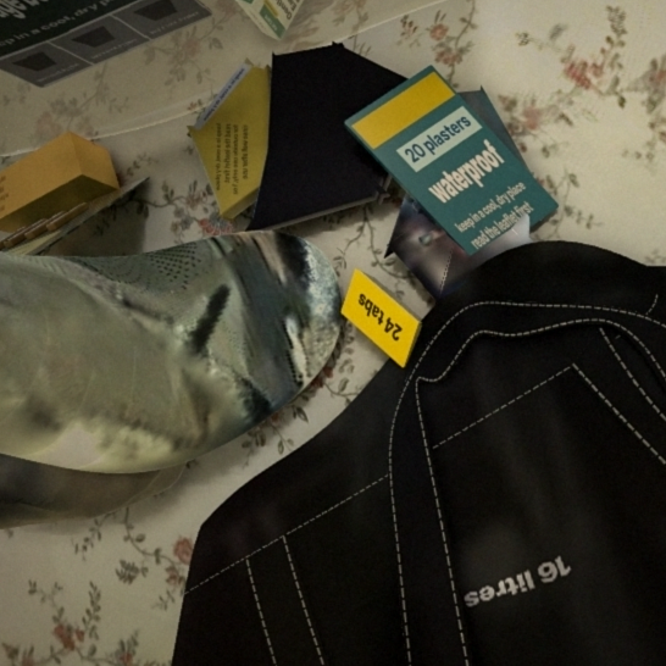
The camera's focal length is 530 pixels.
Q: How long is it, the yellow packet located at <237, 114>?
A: 122 mm
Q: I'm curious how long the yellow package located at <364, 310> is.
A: 63 mm
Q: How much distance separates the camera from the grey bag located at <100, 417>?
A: 308 mm
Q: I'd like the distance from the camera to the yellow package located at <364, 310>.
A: 375 mm
